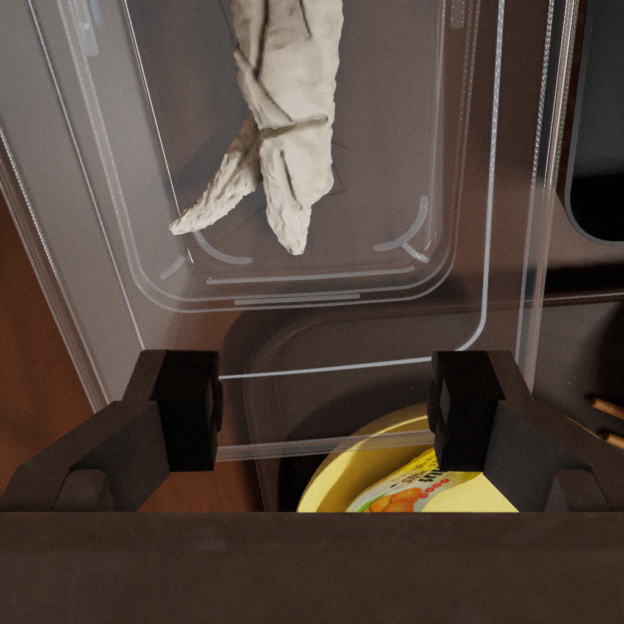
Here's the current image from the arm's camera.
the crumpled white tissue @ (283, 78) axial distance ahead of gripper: 0.110 m
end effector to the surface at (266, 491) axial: 0.127 m
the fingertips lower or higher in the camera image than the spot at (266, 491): higher
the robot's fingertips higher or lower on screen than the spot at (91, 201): lower
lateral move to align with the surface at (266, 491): left by 0.027 m
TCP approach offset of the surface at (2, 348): 0.147 m
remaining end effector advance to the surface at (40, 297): 0.147 m
